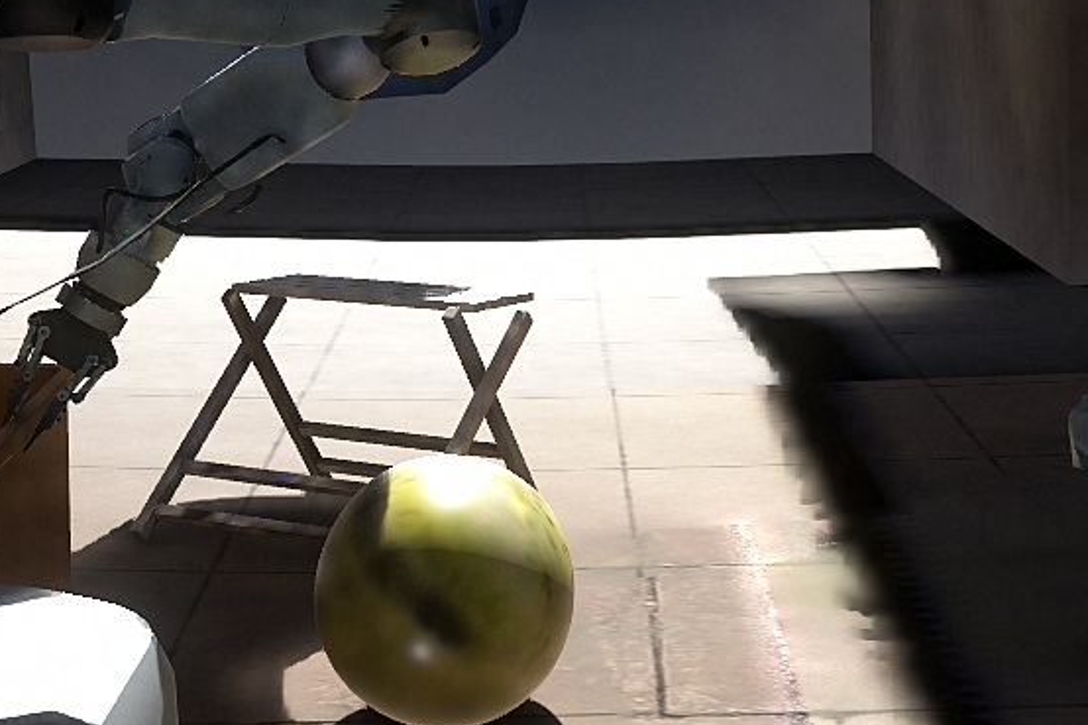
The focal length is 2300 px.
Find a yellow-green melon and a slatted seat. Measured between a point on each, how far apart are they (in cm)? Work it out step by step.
Yellow-green melon: at (448, 651), depth ≈ 202.3 cm
Slatted seat: at (262, 323), depth ≈ 298.9 cm
Difference in the image plane ≈ 39.0 cm
Depth difference = 298.9 - 202.3 = 96.6 cm
Straight-line distance = √(difference in the image plane² + depth difference²) = √(39.0² + 96.6²) = 104.2 cm
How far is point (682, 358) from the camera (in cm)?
398.2
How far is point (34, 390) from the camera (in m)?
2.356
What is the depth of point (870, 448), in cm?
323.4
